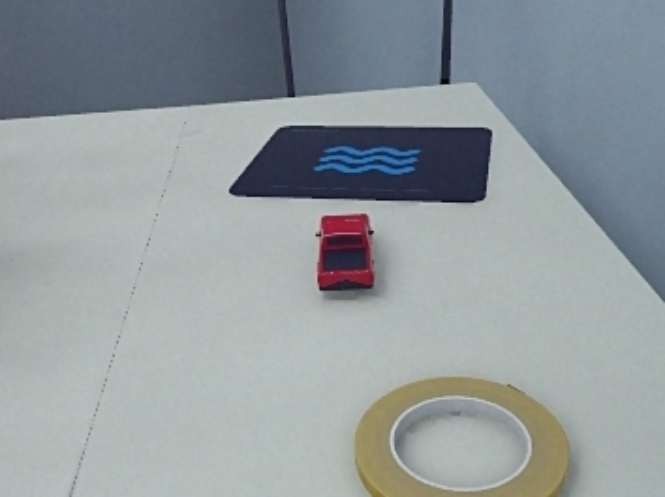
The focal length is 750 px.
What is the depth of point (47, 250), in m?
0.677
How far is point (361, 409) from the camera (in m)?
0.461
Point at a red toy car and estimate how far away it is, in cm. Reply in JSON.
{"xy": [340, 239], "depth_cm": 59.6}
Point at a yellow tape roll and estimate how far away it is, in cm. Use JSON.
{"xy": [399, 496], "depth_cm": 38.4}
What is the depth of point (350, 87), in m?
1.772
